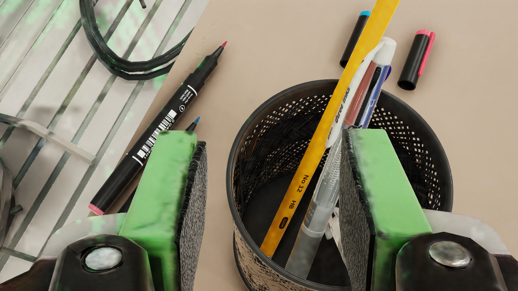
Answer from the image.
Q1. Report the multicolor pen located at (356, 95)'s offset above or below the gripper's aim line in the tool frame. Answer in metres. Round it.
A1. It's 0.02 metres down.

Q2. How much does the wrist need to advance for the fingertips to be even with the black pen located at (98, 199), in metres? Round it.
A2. Approx. 0.15 metres.

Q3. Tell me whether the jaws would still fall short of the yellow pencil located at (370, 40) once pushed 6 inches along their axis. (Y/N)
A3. N

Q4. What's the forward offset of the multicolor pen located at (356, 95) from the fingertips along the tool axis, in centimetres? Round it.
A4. Approximately 10 centimetres.

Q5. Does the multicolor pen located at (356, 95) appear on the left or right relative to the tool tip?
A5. For the multicolor pen located at (356, 95), it's right.

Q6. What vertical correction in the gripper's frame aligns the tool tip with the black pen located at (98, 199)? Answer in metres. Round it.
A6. It's 0.10 metres down in the gripper's frame.

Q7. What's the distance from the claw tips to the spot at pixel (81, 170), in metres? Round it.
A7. Something like 0.38 metres.

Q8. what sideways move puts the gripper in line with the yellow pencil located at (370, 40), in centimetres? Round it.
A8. It's 4 centimetres to the right.

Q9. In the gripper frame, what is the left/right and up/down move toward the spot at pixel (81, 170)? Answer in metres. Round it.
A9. It's 0.15 metres to the left and 0.16 metres down.

